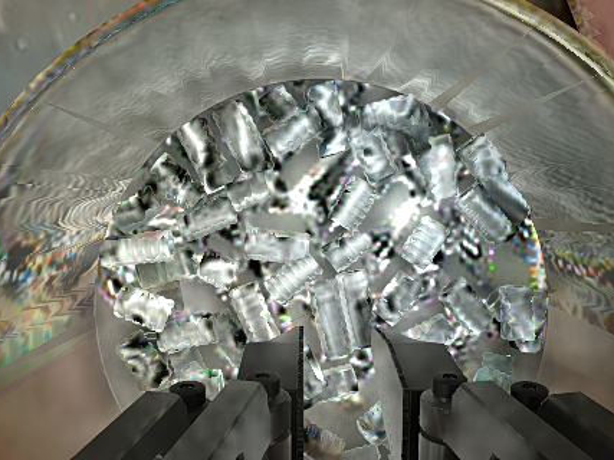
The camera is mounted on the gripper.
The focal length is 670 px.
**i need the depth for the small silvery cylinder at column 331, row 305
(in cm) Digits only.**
19.7

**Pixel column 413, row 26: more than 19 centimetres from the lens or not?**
No

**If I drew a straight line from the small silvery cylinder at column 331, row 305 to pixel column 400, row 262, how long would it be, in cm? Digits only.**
2.7

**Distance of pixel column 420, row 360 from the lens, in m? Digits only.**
0.140

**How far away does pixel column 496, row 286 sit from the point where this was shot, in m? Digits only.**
0.208

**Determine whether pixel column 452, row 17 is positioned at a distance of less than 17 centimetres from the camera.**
Yes

